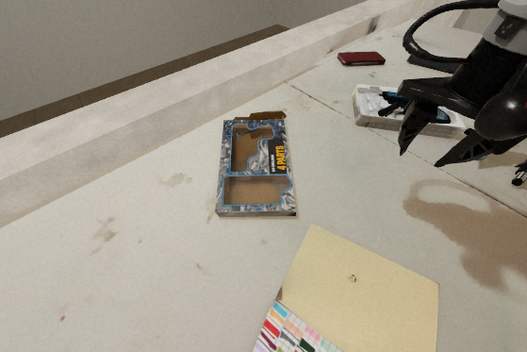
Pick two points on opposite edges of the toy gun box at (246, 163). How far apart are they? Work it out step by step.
True span ~ 15.3 cm
Edge pixels: (219, 164), (289, 162)
Apparent span = sqrt((289 - 219)**2 + (164 - 162)**2) = 70 px
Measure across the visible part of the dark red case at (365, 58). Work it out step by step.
True span ~ 15.8 cm
Edge pixels: (338, 59), (383, 58)
Apparent span = sqrt((383 - 338)**2 + (59 - 58)**2) = 45 px
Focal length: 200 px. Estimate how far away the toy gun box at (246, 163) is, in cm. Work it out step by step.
Depth = focal length * true span / apparent span = 200 * 15.3 / 70 = 43.7 cm
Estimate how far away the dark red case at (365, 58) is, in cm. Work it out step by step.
Depth = focal length * true span / apparent span = 200 * 15.8 / 45 = 70.2 cm
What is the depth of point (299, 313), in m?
0.295
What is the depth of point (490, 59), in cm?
18.6
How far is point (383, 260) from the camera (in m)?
0.334
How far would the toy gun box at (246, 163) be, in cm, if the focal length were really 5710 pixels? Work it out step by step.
Depth = focal length * true span / apparent span = 5710 * 15.3 / 70 = 1248.0 cm
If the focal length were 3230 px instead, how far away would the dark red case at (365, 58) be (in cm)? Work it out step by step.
Depth = focal length * true span / apparent span = 3230 * 15.8 / 45 = 1134.1 cm
